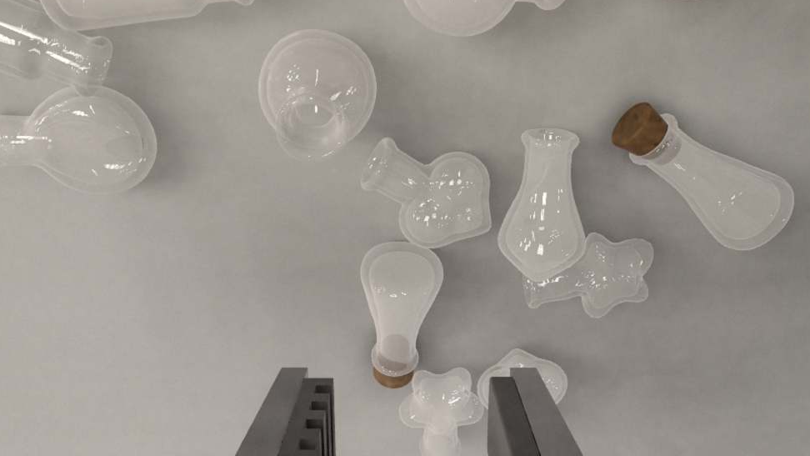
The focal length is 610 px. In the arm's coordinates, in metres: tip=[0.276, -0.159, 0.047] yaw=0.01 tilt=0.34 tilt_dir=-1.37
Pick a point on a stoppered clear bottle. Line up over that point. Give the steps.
Stoppered clear bottle: at (385, 273)
Spot straight below the gripper: (393, 232)
Offset right in the picture: about -0.002 m
Offset up in the picture: about -0.002 m
Picture right, in the arm's axes = (cos(yaw), sin(yaw)) = (cos(0.01), sin(0.01)) = (1.000, 0.010)
Picture up, in the arm's axes = (-sin(yaw), cos(yaw)) = (-0.010, 1.000)
Move = offset right * picture right + offset up * picture up = -0.002 * (1.000, 0.010) + (-0.002) * (-0.010, 1.000) = (-0.002, -0.002) m
New position = tip + move = (0.276, -0.159) + (-0.002, -0.002) = (0.274, -0.161) m
Distance to move = sqrt((-0.002)^2 + (-0.002)^2) = 0.003 m
Lined up before moving (within 0.02 m)? 0.003 < 0.02, so yes
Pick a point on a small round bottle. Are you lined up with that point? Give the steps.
Small round bottle: at (310, 100)
Spot straight below the gripper: (393, 232)
Offset right in the picture: about -0.012 m
Offset up in the picture: about 0.037 m
Picture right, in the arm's axes = (cos(yaw), sin(yaw)) = (cos(0.01), sin(0.01)) = (1.000, 0.010)
Picture up, in the arm's axes = (-sin(yaw), cos(yaw)) = (-0.010, 1.000)
Move = offset right * picture right + offset up * picture up = -0.012 * (1.000, 0.010) + 0.037 * (-0.010, 1.000) = (-0.012, 0.037) m
New position = tip + move = (0.276, -0.159) + (-0.012, 0.037) = (0.264, -0.122) m
Distance to move = sqrt((-0.012)^2 + 0.037^2) = 0.039 m
Lined up (within 0.02 m)? 0.039 >= 0.02, so no
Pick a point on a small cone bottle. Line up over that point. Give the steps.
Small cone bottle: at (735, 212)
Spot straight below the gripper: (393, 232)
Offset right in the picture: about 0.060 m
Offset up in the picture: about 0.010 m
Picture right, in the arm's axes = (cos(yaw), sin(yaw)) = (cos(0.01), sin(0.01)) = (1.000, 0.010)
Picture up, in the arm's axes = (-sin(yaw), cos(yaw)) = (-0.010, 1.000)
Move = offset right * picture right + offset up * picture up = 0.060 * (1.000, 0.010) + 0.010 * (-0.010, 1.000) = (0.060, 0.011) m
New position = tip + move = (0.276, -0.159) + (0.060, 0.011) = (0.336, -0.148) m
Distance to move = sqrt(0.060^2 + 0.011^2) = 0.061 m
Lined up before moving (within 0.02 m)? 0.061 >= 0.02, so no
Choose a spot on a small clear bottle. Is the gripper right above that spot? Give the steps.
Small clear bottle: at (433, 191)
Spot straight below the gripper: (393, 232)
Offset right in the picture: about 0.007 m
Offset up in the picture: about 0.014 m
Picture right, in the arm's axes = (cos(yaw), sin(yaw)) = (cos(0.01), sin(0.01)) = (1.000, 0.010)
Picture up, in the arm's axes = (-sin(yaw), cos(yaw)) = (-0.010, 1.000)
Move = offset right * picture right + offset up * picture up = 0.007 * (1.000, 0.010) + 0.014 * (-0.010, 1.000) = (0.007, 0.014) m
New position = tip + move = (0.276, -0.159) + (0.007, 0.014) = (0.283, -0.145) m
Distance to move = sqrt(0.007^2 + 0.014^2) = 0.016 m
Lined up (within 0.02 m)? 0.016 < 0.02, so yes
